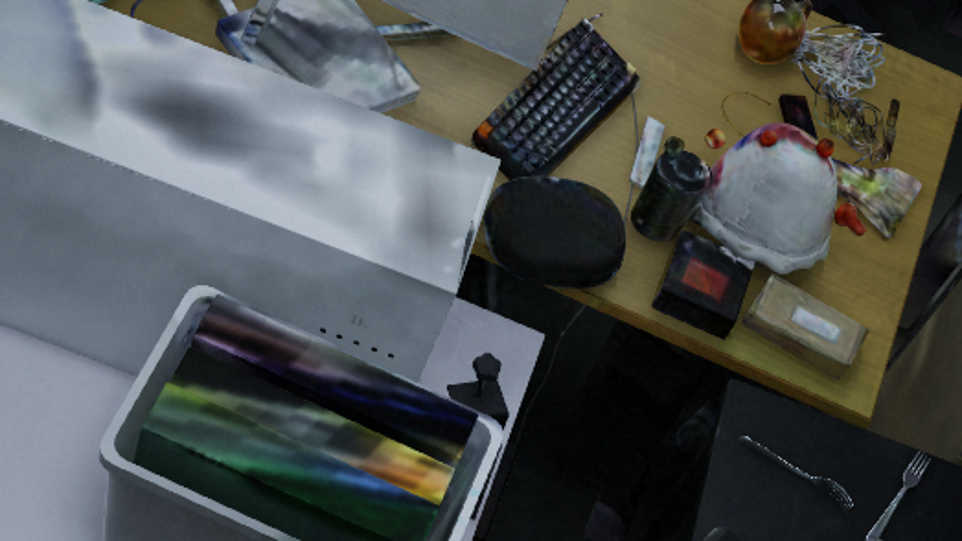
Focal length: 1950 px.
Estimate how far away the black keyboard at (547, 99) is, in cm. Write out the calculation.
Physical size ≈ 12.9 cm
Endpoints: (526, 78), (586, 138)
Size in pixels = √((586 - 526)² + (138 - 78)²) = 85 px
Distance = focal length · physical size / size in pixels = 1950 · 12.9 / 85 = 295.9 cm
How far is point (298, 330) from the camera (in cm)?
240.5
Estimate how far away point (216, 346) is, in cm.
231.9
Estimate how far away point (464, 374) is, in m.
2.772
